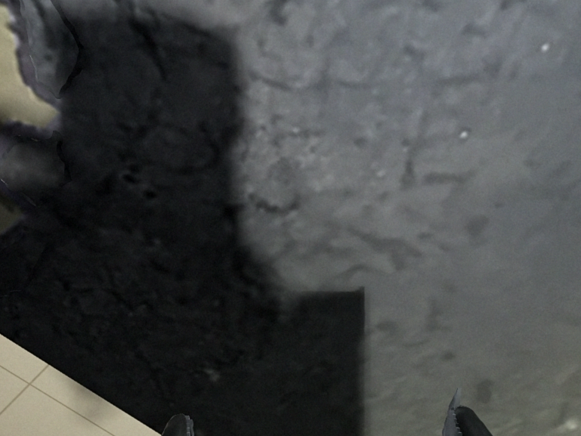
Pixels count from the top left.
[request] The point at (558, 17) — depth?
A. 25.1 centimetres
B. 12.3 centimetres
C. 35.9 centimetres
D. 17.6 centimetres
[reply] B.
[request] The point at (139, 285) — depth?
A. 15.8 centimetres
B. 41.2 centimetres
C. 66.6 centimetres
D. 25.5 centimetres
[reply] A.
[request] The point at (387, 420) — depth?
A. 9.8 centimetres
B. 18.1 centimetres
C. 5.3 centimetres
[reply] B.
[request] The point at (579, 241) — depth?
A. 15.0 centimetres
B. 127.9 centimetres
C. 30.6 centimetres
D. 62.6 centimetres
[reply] A.
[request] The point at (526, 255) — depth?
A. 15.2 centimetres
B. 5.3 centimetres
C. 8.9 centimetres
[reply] A.
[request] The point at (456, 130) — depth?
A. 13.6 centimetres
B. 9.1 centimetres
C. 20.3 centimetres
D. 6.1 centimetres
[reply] A.
